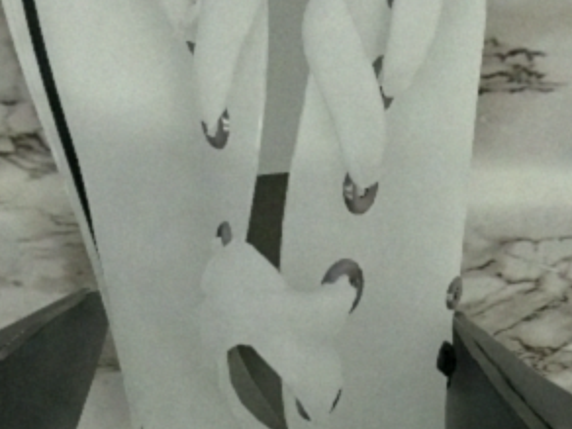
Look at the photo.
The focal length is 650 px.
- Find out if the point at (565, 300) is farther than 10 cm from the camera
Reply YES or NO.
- YES
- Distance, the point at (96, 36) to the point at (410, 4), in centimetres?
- 5.0 cm
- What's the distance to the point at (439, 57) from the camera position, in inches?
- 4.2 in
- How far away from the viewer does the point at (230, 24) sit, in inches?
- 3.5 in
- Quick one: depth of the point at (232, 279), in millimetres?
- 94 mm
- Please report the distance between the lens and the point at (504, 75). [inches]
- 6.2 in
